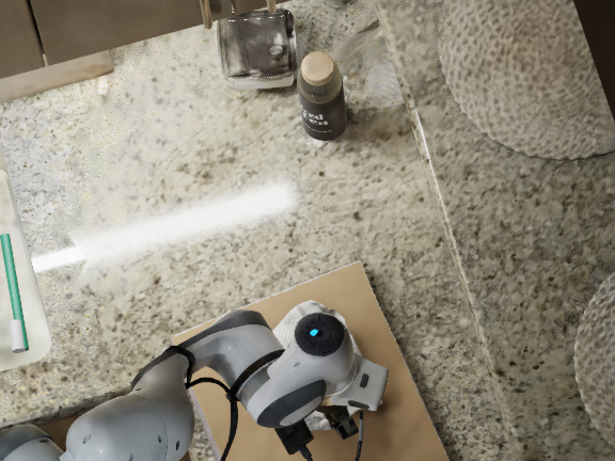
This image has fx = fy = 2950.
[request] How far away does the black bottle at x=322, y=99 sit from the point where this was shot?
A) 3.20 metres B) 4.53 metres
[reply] B)
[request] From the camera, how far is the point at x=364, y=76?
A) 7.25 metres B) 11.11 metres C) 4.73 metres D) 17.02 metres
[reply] C)
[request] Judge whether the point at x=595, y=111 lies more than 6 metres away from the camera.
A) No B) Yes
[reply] A)
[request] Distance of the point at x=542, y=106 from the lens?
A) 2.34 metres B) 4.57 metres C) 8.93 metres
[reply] B)
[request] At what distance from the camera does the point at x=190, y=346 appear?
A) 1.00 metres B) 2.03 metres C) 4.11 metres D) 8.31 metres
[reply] C)
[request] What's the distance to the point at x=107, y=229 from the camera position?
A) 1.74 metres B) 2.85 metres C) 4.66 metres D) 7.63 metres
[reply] C)
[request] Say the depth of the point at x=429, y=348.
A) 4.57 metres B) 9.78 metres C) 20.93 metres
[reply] A)
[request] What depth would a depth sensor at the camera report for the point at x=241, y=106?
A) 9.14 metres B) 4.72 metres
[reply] B)
